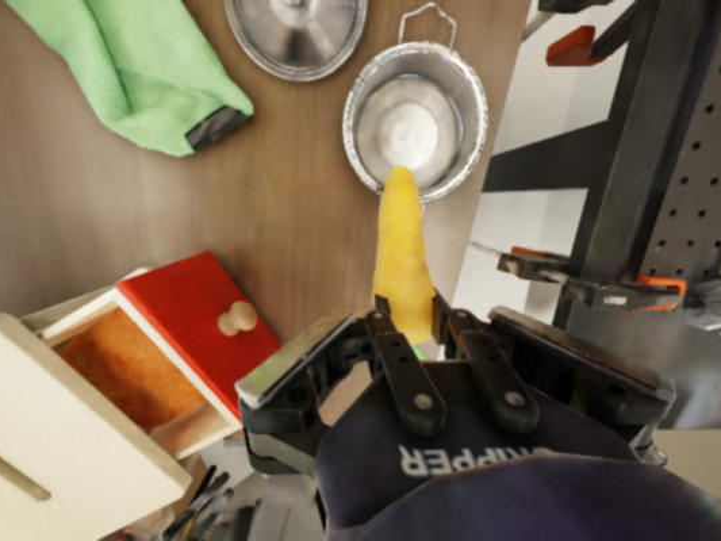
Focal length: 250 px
The distance separating the steel pot at <397, 93> and the green cloth at <106, 49> is roughly 206 millimeters.
Seen from the camera, the green cloth at <106, 49> lies at a depth of 176 millimeters.
Between pixel <295, 333> and the steel pot at <397, 93>, the greater distance from the camera belongs to pixel <295, 333>.
Pixel <371, 221> lies at roughly 222 millimeters from the camera.
Relative to the camera, the plush carrot at <399, 229> sits at a depth of 140 millimeters.
